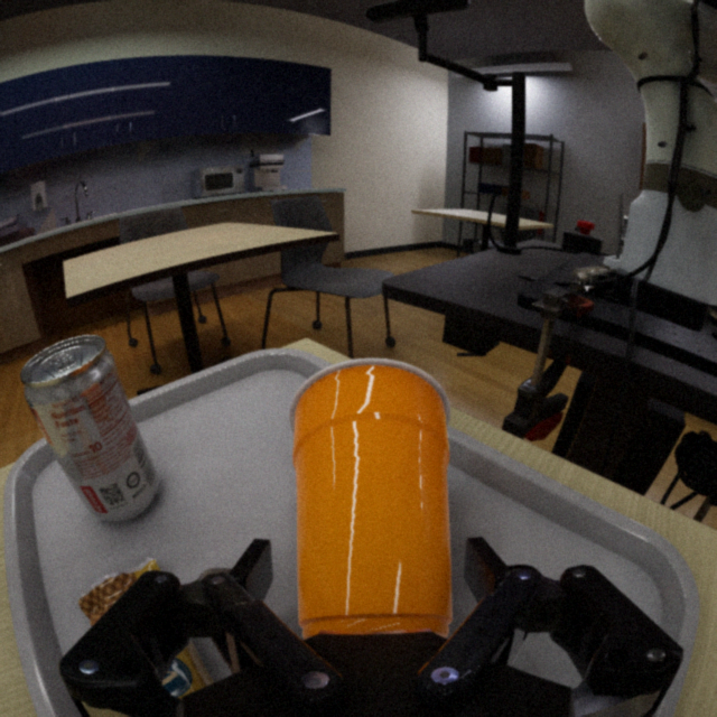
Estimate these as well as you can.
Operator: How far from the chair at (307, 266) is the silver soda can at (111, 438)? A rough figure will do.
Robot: 182 cm.
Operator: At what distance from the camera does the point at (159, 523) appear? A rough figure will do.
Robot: 18 cm.
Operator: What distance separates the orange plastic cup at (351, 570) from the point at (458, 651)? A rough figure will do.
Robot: 5 cm.
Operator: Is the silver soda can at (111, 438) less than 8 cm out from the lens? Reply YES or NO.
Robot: NO.
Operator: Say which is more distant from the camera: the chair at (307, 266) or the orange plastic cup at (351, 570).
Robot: The chair.
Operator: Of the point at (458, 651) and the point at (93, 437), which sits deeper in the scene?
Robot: The point at (93, 437).
